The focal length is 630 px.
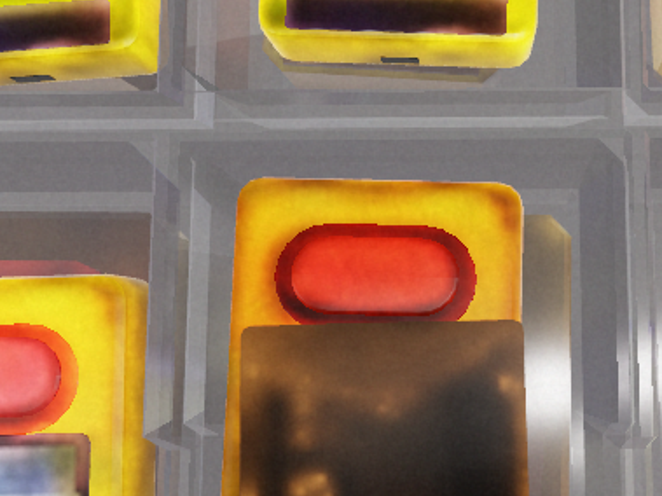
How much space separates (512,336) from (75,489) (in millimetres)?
89

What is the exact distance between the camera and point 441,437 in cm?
11.7

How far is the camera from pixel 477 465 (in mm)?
115

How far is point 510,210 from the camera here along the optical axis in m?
0.122

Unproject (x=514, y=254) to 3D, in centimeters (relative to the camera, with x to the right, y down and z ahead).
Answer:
(3.7, 0.1, 12.1)

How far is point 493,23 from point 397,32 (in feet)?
0.065

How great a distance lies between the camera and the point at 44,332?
13.9 centimetres

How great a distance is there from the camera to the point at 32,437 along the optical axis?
137mm

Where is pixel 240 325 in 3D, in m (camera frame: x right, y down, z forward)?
(-0.017, 0.016, 0.131)

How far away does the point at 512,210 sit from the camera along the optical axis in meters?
0.122

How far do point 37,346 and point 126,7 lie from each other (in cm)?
7.1

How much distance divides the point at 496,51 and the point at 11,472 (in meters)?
0.128

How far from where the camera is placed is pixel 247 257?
133mm

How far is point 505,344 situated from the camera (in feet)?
0.383

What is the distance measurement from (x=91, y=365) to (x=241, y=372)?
0.031 m

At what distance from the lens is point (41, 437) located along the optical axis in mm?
137

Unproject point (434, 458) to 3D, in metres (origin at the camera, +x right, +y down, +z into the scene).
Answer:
(0.020, 0.040, 0.117)
